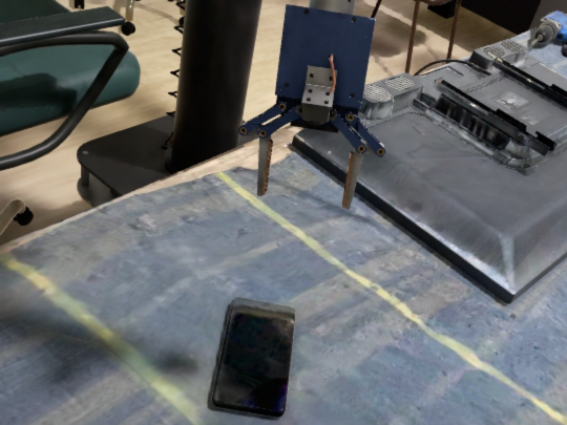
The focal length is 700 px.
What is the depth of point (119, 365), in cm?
73.3
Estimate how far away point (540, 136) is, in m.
1.137
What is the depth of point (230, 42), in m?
1.486
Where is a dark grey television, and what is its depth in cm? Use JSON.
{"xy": [469, 143], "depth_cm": 116.5}
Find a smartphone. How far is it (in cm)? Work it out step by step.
Pixel: (257, 388)
Endpoints: (221, 350), (290, 363)
Apparent span = sqrt((290 - 221)^2 + (363 - 350)^2) = 70 px
Real span ≈ 7.7 cm
Depth = focal length * real span / apparent span = 700 * 7.7 / 70 = 77.0 cm
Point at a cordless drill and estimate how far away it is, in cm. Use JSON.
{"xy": [551, 29], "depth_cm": 170.1}
